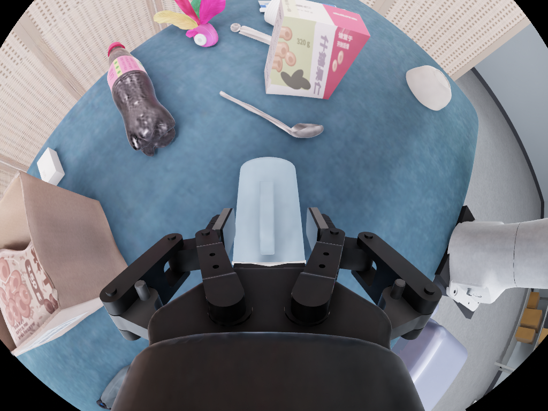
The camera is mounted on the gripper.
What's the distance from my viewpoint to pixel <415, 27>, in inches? About 22.9in.
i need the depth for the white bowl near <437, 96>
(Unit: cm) About 32.8cm.
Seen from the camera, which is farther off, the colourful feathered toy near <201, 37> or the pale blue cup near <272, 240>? The colourful feathered toy.
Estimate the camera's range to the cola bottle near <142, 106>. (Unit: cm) About 21.4cm.
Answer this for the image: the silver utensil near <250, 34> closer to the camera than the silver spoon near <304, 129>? No.
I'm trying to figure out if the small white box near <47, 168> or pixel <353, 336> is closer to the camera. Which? Pixel <353, 336>.
